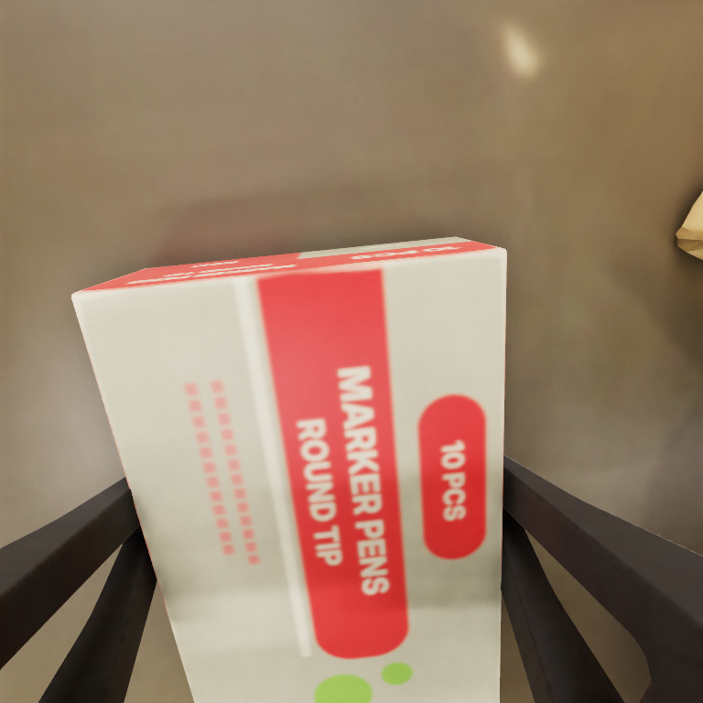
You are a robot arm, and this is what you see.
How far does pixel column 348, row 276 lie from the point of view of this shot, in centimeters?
About 7.9cm

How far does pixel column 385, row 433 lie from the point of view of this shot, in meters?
About 0.089m

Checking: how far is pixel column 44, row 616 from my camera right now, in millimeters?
About 65mm

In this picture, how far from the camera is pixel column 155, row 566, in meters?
About 0.097m

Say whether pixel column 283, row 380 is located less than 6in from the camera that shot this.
Yes

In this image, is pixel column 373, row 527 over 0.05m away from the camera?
Yes

